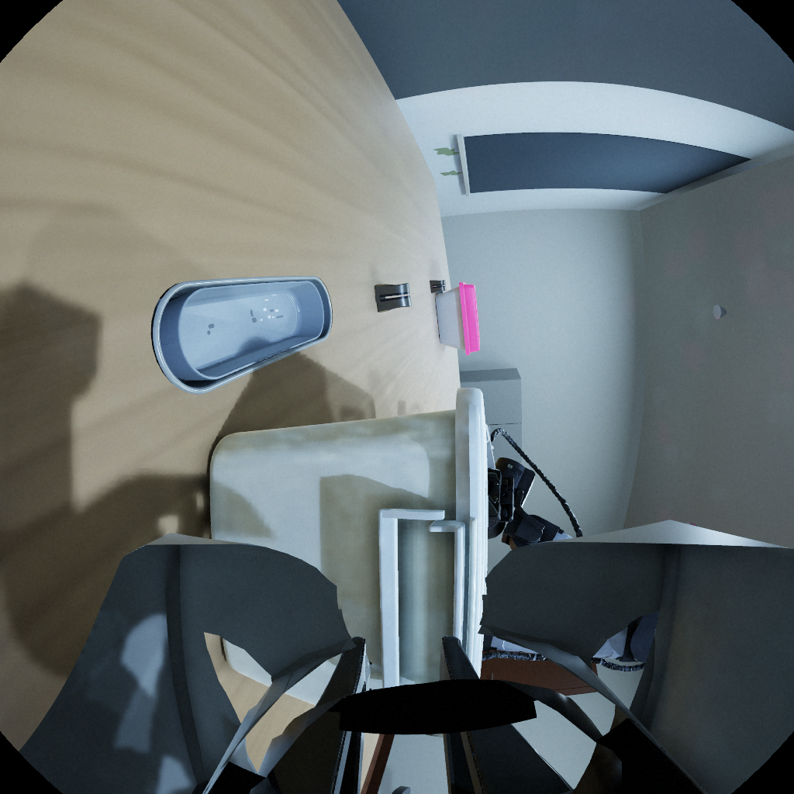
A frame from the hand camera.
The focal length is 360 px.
The pink lidded storage box at (x=465, y=332) length in cm? Roughly is fine.
Answer: 21 centimetres
Seen from the camera, which is farther off, the grey clip at (x=382, y=288) or the pink lidded storage box at (x=465, y=332)?
Answer: the pink lidded storage box
How do the grey oval tray at (x=278, y=316) and the white box lid at (x=470, y=588) compare, which is closer to the camera?
Answer: the white box lid
